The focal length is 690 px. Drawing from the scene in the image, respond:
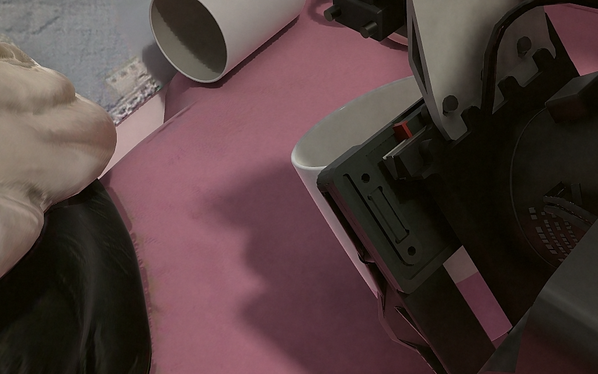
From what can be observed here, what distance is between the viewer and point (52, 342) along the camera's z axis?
32.0cm

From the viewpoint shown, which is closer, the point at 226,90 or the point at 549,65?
the point at 549,65

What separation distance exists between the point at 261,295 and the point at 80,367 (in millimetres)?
107

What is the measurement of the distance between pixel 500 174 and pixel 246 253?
22.6 centimetres

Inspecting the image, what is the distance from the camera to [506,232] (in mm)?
226

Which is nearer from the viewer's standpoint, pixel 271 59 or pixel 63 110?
pixel 63 110

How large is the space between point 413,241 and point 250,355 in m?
0.169

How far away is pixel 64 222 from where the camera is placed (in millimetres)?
391

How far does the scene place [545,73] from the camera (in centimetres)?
24.3

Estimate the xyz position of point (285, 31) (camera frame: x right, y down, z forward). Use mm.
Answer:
(-12, -137, 604)

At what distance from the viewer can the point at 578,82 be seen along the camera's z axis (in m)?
0.207

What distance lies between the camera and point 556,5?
1.942 feet

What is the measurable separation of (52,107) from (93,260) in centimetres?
9.6

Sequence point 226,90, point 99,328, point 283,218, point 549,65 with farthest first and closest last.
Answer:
point 226,90, point 283,218, point 99,328, point 549,65

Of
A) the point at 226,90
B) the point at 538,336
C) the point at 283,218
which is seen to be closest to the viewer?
the point at 538,336

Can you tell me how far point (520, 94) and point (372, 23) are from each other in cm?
5.9

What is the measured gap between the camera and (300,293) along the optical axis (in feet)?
1.291

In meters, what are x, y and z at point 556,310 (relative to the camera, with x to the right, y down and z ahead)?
(0.041, 0.020, 0.109)

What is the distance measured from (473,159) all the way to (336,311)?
178 mm

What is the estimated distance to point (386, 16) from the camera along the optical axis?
0.730 feet

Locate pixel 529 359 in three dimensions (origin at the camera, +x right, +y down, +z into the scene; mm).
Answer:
(39, 29, 117)

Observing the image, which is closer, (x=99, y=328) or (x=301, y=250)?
(x=99, y=328)

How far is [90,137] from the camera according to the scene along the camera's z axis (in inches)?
16.34
